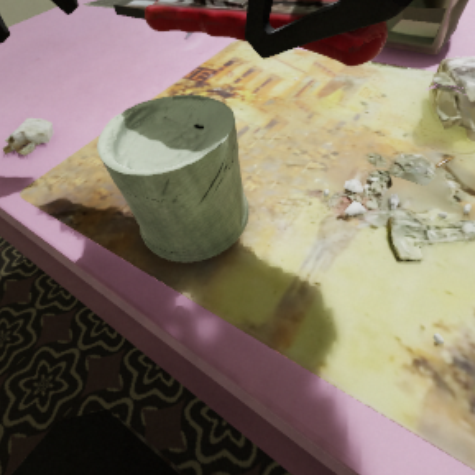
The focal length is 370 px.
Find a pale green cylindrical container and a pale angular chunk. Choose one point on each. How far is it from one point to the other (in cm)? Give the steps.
Pale green cylindrical container: at (145, 158), depth ≈ 21.3 cm
Pale angular chunk: at (40, 132), depth ≈ 36.5 cm
Gap across the image ≈ 15.3 cm
Depth gap = 36.5 − 21.3 = 15.2 cm
Total distance = √(gap across the image² + depth gap²) = √(15.3² + 15.2²) = 21.6 cm
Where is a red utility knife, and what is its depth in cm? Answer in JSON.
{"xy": [209, 10], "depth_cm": 19.8}
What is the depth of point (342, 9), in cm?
12.8
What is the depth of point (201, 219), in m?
0.221
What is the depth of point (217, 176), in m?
0.208
